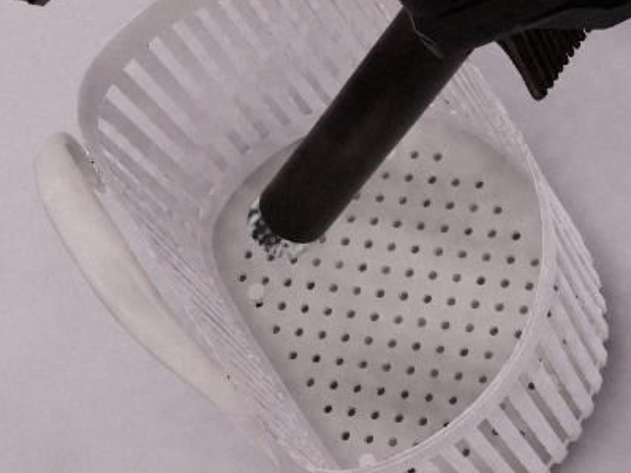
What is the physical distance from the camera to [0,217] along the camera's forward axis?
790 millimetres

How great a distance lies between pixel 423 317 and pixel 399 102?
0.114 m

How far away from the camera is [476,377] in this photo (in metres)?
0.728

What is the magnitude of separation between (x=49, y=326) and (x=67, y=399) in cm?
2.3

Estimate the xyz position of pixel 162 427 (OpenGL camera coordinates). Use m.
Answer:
(-0.042, -0.053, -0.754)

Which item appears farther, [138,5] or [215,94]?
[138,5]

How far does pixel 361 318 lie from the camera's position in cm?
74.3

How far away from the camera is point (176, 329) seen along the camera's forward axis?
61.4 centimetres

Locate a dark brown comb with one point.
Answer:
(307, 193)

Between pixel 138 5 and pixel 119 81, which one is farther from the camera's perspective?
pixel 138 5

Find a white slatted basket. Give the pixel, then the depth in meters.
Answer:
(222,301), 0.750 meters

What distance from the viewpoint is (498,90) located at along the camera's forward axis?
0.757 metres

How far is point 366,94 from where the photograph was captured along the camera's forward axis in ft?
2.100

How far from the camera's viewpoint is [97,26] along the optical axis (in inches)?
31.53

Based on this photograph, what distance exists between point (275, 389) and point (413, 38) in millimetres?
143

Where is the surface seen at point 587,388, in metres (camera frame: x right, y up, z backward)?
(0.071, -0.040, -0.718)

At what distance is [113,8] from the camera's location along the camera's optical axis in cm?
80.1

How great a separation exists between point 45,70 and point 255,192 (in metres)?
0.081
